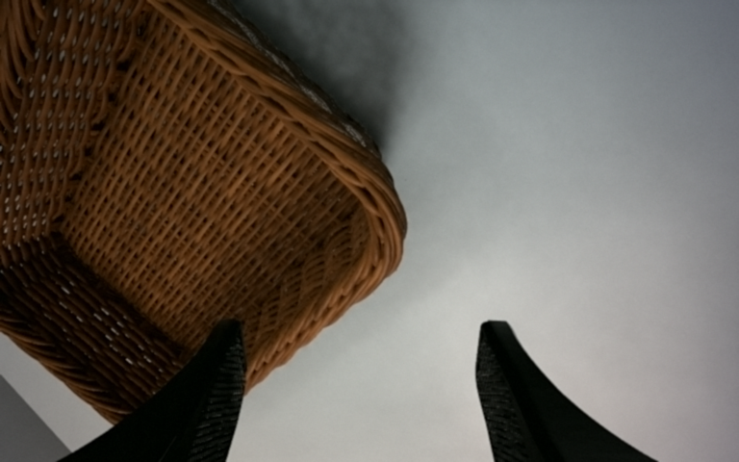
| jaw tips to the brown wicker basket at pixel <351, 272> forward along the gripper's axis | 6.8 cm |
| fingertip centering move for the spot at pixel <342, 47> | left 1.0 cm, then up 5.6 cm |
| the spot at pixel <8, 322> along-axis offset from the fingertips | 16.4 cm |
| sideways move to the brown wicker basket | left 0.5 cm |
